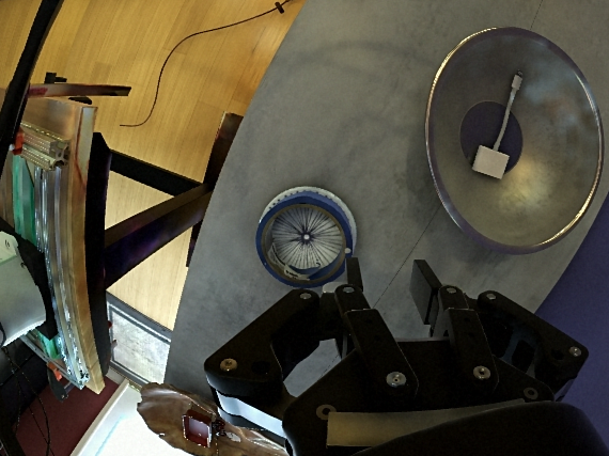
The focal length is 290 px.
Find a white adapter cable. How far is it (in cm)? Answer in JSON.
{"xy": [495, 160], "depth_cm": 24.6}
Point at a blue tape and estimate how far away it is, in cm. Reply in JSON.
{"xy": [284, 270], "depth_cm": 28.5}
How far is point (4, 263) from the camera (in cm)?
22.7
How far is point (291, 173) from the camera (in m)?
0.283
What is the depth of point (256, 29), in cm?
84.0
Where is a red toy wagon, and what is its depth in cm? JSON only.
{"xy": [201, 420], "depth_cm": 37.3}
